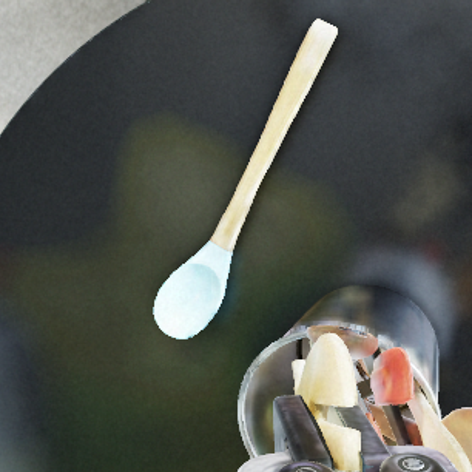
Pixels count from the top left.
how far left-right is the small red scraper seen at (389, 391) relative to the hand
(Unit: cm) right: 9.9
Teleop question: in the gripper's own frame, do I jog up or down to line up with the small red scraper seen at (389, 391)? down
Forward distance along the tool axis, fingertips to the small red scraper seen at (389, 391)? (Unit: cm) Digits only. 22.8
